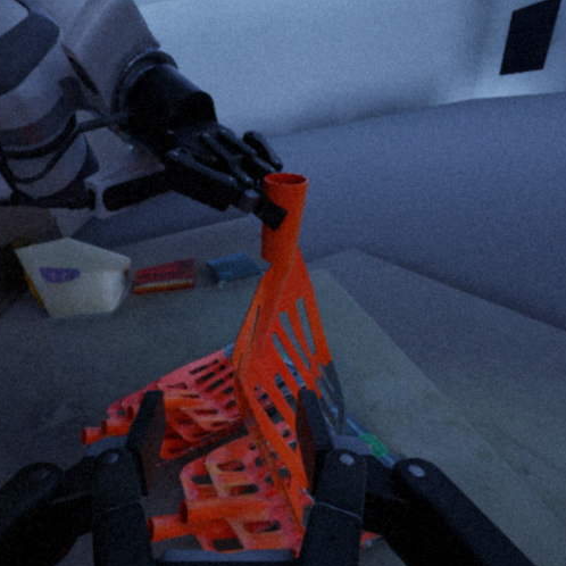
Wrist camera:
Is the blue case seen at (x=230, y=272) further away from the camera than the off-white angular container seen at (x=77, y=288)?
[A] No
[B] Yes
-> [B] Yes
Depth check: which is nearer the camera, the surface at (x=90, y=292) or the surface at (x=89, y=466)?
[A] the surface at (x=90, y=292)
[B] the surface at (x=89, y=466)
-> [B] the surface at (x=89, y=466)
Depth estimate for the surface at (x=354, y=440), please.
[A] 0.36 meters
[B] 0.20 meters
[C] 0.11 meters
-> [C] 0.11 meters
How far is the surface at (x=304, y=397) from me, looking through this camera?
[A] 0.26 meters
[B] 0.13 meters
-> [B] 0.13 meters
Tell me the distance between the camera and the surface at (x=214, y=135).
[A] 0.50 meters
[B] 0.34 meters
-> [B] 0.34 meters
If I'm looking through this camera, how far away is the surface at (x=43, y=286)?
[A] 1.50 meters
[B] 2.42 meters
[C] 6.30 meters
[D] 3.91 meters
-> [A] 1.50 meters
I'd like to know the distance between the blue case seen at (x=230, y=272) and the surface at (x=400, y=550).
[A] 0.76 meters
[B] 3.60 meters
[C] 1.65 meters
-> [C] 1.65 meters
What's the distance from my viewpoint to the surface at (x=400, y=550)?
[A] 0.09 meters
[B] 0.02 meters
[C] 0.05 meters
-> [A] 0.09 meters
